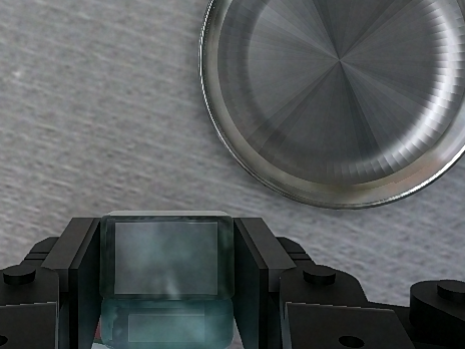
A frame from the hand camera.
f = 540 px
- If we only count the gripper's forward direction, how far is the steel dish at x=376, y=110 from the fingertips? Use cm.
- 14 centimeters
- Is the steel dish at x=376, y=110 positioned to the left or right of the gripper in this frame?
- Right
